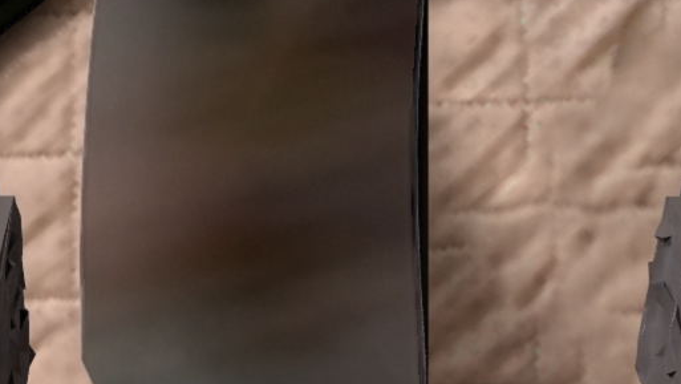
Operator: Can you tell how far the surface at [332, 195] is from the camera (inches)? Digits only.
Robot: 7.4
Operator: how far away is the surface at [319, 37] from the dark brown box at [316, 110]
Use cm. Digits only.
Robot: 1.0
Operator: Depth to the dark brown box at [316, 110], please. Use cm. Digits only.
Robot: 18.8
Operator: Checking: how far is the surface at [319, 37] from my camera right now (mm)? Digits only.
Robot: 189
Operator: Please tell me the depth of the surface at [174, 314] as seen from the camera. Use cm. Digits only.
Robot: 18.5
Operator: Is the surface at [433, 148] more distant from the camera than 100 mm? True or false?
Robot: True
